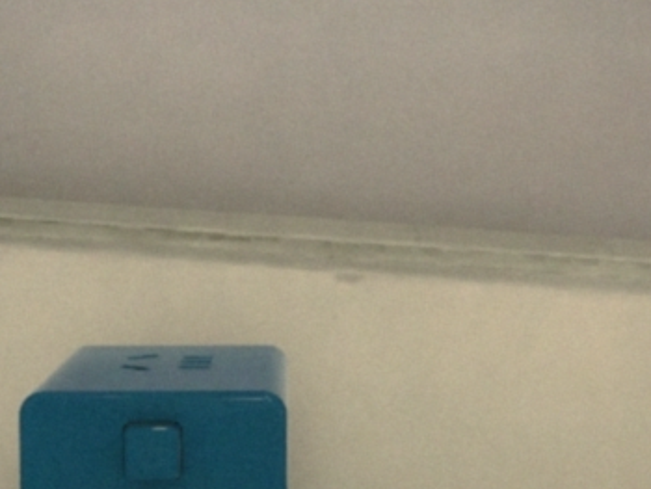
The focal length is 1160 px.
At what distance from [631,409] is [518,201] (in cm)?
10.3

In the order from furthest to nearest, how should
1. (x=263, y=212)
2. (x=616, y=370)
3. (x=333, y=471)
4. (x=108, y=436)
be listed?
1. (x=263, y=212)
2. (x=616, y=370)
3. (x=333, y=471)
4. (x=108, y=436)

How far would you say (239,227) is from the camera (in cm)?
43.3

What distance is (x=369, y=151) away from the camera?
41.8 centimetres

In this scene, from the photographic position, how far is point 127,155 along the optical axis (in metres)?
0.430

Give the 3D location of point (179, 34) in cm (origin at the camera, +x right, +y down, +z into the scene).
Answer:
(-4.9, -7.0, 38.4)

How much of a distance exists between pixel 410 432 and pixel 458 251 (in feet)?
0.340

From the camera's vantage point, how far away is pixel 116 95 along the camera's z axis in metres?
0.408

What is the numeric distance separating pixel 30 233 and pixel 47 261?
56mm

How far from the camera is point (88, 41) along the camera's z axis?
0.390 metres

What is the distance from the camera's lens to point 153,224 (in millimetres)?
434

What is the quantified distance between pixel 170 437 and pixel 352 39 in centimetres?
17.1

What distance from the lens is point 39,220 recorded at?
0.435 metres

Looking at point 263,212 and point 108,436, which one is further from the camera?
point 263,212

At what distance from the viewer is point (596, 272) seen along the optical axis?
0.433 m

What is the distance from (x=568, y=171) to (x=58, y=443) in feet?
0.748

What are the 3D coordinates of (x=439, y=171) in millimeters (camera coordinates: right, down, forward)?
(42, -26, 423)

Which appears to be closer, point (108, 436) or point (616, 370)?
point (108, 436)

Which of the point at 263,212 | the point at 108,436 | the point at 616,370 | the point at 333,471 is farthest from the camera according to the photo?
the point at 263,212

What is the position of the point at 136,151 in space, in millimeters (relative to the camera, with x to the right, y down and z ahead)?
(-70, -34, 428)

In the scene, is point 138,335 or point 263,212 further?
point 263,212

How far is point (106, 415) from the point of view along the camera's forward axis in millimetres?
258

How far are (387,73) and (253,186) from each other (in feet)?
0.252
